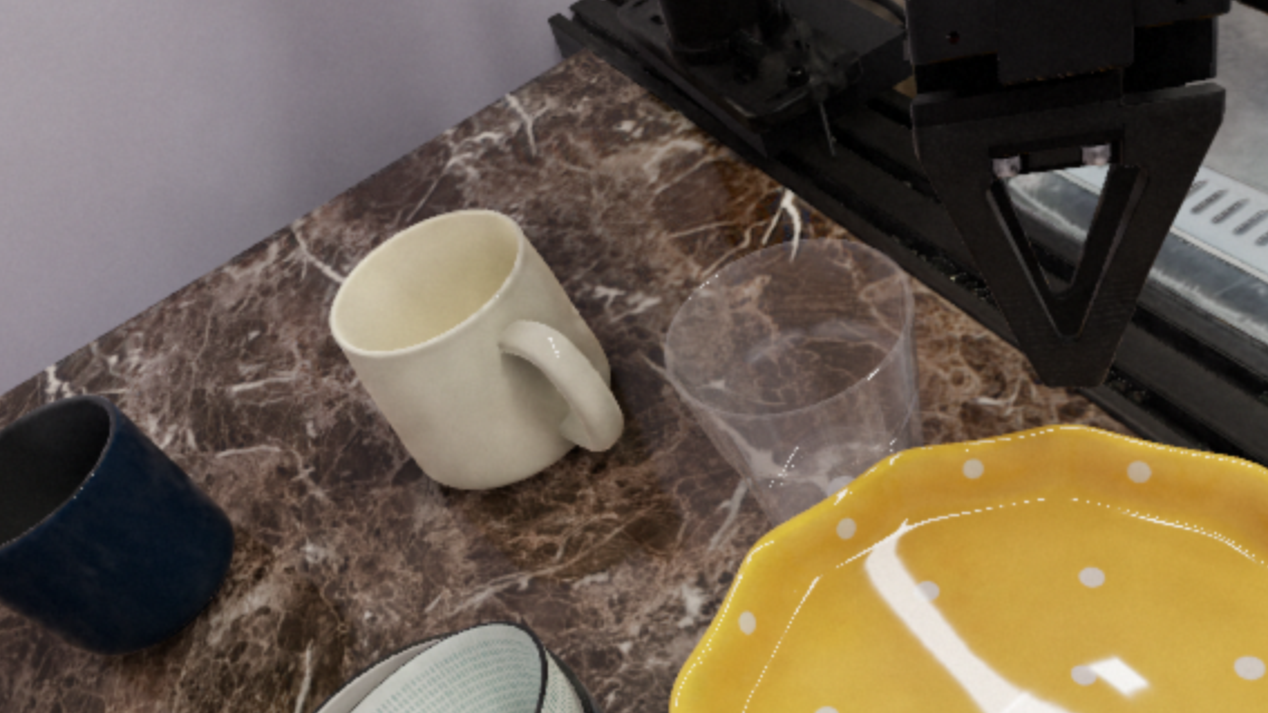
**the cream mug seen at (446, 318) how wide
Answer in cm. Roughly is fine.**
9

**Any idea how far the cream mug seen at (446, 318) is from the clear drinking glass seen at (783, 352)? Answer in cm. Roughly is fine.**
19

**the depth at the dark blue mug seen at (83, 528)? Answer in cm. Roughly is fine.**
40

